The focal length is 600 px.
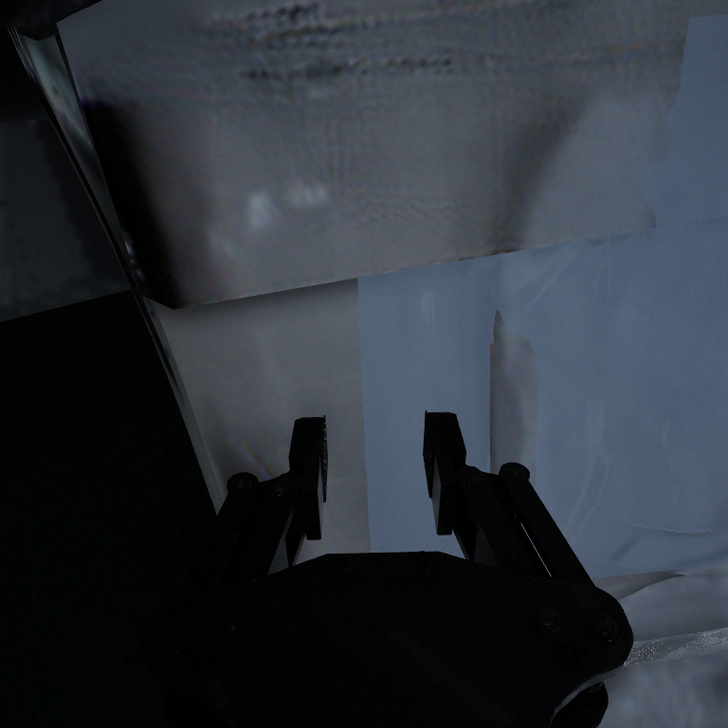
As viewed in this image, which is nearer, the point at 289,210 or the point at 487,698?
the point at 487,698

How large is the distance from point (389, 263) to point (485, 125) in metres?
0.049

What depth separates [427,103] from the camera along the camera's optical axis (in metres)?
0.170

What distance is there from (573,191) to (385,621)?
135mm

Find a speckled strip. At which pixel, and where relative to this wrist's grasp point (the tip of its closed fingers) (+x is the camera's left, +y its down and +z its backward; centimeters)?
[650, 648], offset (-12.1, 10.4, -8.4)

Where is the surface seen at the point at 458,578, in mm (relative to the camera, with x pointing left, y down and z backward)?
(-19, 43, -120)

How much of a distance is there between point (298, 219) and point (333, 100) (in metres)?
0.035

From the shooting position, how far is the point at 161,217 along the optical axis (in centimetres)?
18.2

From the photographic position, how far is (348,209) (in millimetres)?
182

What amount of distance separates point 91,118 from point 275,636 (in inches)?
5.78

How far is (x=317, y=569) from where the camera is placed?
4.81 inches

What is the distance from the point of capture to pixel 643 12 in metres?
0.162

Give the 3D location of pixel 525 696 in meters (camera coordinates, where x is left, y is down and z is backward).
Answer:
(-0.027, 0.056, -0.101)

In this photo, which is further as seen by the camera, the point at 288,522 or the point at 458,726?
the point at 288,522

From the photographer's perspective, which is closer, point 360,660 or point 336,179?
point 360,660

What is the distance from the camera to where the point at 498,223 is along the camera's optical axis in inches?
7.27

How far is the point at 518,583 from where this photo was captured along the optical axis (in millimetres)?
119

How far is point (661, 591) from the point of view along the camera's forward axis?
0.851 feet
